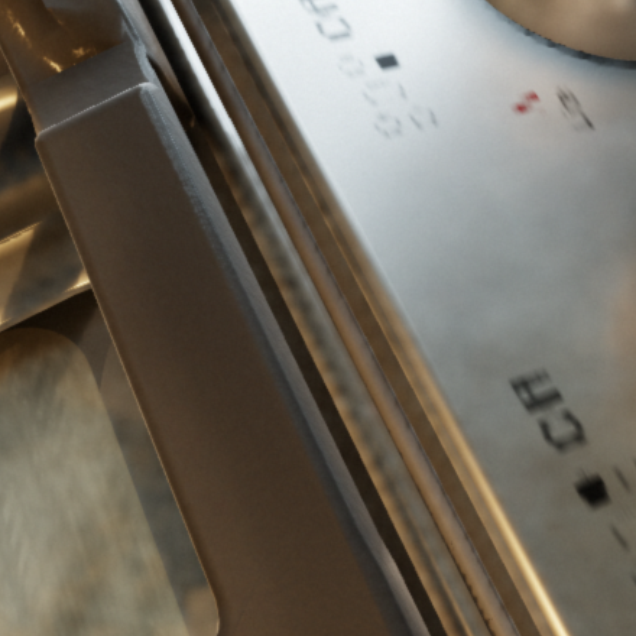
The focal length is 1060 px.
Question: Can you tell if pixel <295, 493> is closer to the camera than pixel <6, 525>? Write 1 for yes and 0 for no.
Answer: 1

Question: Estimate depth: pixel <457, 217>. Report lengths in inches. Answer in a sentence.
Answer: It's about 5.4 in away.

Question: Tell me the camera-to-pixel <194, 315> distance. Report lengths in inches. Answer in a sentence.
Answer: It's roughly 4.9 in from the lens.

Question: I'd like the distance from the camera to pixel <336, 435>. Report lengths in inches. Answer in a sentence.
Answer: It's about 6.0 in away.

